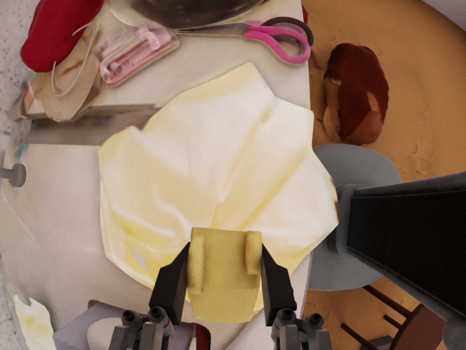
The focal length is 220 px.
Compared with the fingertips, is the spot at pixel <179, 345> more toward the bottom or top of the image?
Bottom.

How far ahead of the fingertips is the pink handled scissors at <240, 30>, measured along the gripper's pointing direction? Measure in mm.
212 millimeters.

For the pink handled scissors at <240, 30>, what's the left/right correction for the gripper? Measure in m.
Right: 0.016 meters.

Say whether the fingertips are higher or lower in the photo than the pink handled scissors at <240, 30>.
Lower.

